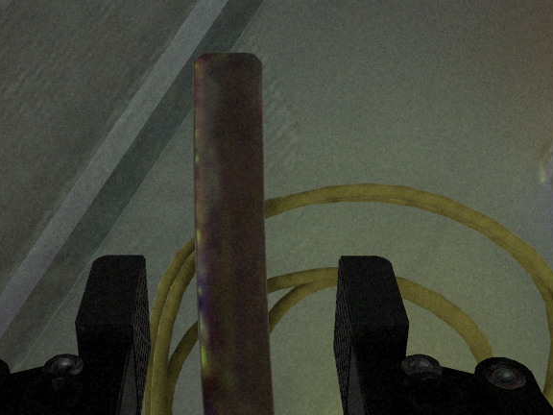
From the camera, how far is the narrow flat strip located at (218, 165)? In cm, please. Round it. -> 15 cm
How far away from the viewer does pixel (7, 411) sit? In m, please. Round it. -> 0.10 m
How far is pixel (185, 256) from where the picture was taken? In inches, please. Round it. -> 6 in
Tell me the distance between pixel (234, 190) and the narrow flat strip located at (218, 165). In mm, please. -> 5 mm
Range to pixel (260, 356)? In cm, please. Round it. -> 15 cm
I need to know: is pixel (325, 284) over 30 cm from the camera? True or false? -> false
